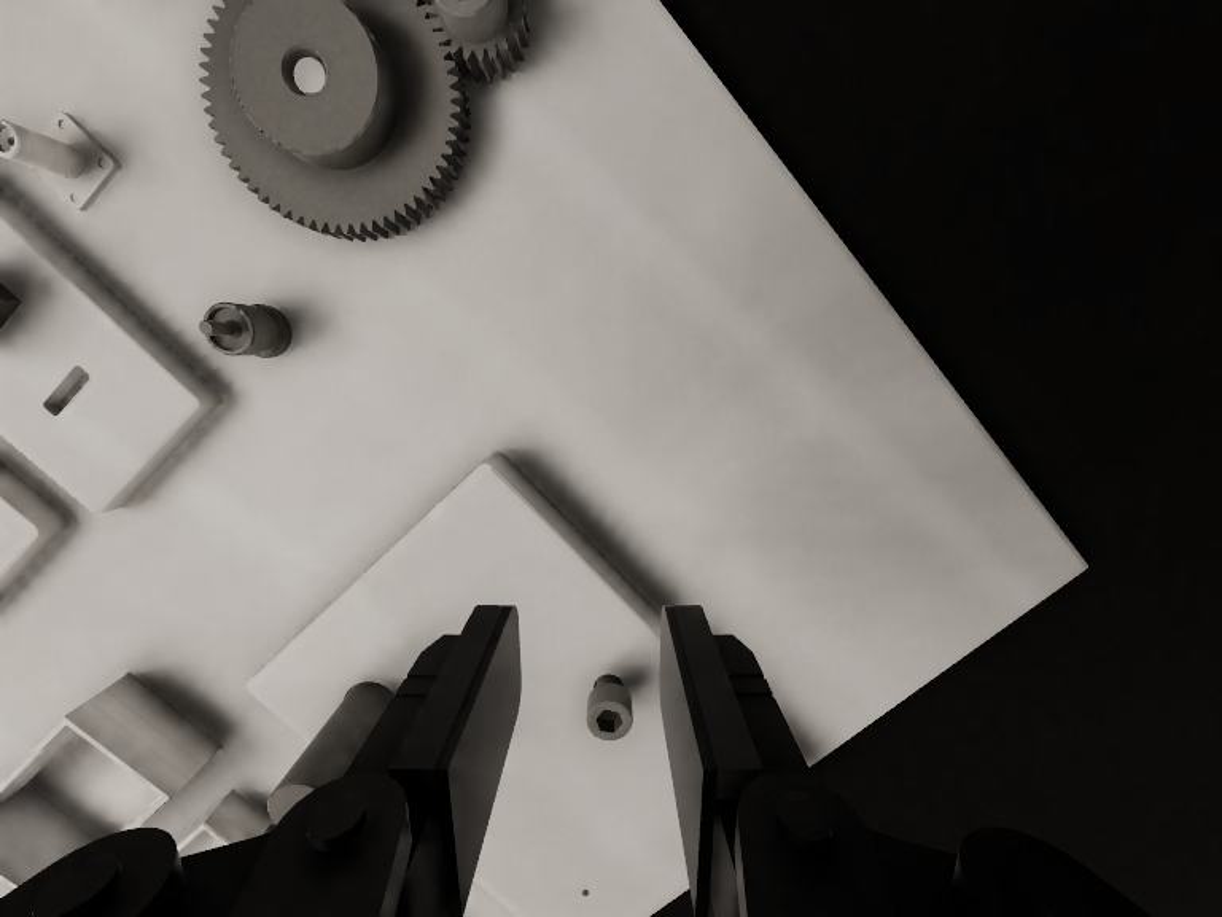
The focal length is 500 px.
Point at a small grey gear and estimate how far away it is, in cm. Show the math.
Position in the image: (495, 50)
Edges: (439, 42), (527, 42)
Apparent size = 527 - 439 = 88 px
True size ≈ 2.2 cm
Distance from the camera = focal length × true size / apparent size = 500 × 2.2 / 88 = 12.5 cm
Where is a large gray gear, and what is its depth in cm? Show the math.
Position in the image: (331, 153)
Edges: (210, 120), (469, 120)
Apparent size = 469 - 210 = 259 px
True size ≈ 6.3 cm
Distance from the camera = focal length × true size / apparent size = 500 × 6.3 / 259 = 12.2 cm
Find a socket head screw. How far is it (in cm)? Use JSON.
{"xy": [610, 688], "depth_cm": 14.0}
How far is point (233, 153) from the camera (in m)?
0.123
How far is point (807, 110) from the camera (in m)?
0.136
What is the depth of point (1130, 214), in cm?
14.1
